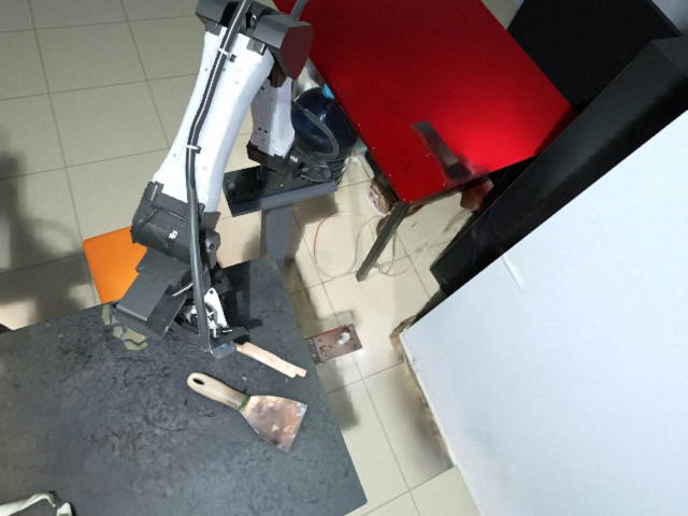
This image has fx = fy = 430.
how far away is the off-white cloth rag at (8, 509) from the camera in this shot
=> 569 millimeters
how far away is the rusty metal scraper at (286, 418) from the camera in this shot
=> 686 millimeters
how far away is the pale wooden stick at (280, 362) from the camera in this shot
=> 725 millimeters
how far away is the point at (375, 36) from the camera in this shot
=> 1475 millimeters
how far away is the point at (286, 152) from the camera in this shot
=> 712 millimeters
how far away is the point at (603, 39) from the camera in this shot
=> 1453 millimeters
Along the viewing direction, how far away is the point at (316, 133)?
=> 1559 millimeters
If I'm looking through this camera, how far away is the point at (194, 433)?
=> 658 millimeters
